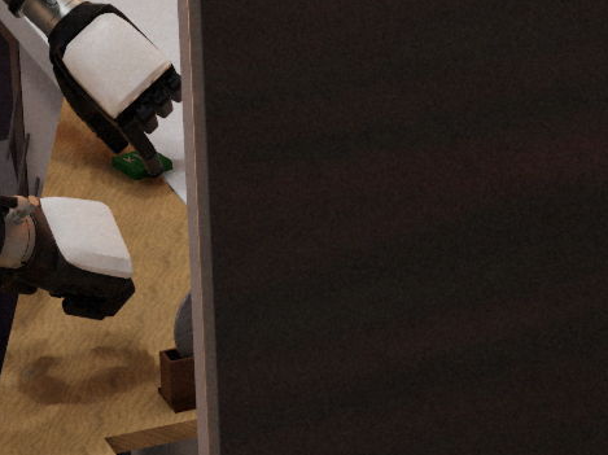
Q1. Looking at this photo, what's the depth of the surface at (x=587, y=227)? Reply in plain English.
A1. Measured from the camera, the surface at (x=587, y=227) is 8.2 ft away.

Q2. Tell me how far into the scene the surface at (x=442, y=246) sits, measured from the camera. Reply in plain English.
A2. From where the picture was taken, the surface at (x=442, y=246) is about 8.1 ft away.

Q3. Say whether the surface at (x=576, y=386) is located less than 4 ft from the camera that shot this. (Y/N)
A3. N

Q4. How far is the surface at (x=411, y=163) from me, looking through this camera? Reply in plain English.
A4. The depth of the surface at (x=411, y=163) is 8.0 ft.

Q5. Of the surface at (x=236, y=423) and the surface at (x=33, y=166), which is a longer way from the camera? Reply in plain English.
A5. Between the surface at (x=236, y=423) and the surface at (x=33, y=166), the more distant from the lens is the surface at (x=33, y=166).

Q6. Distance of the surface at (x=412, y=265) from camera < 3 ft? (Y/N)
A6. N

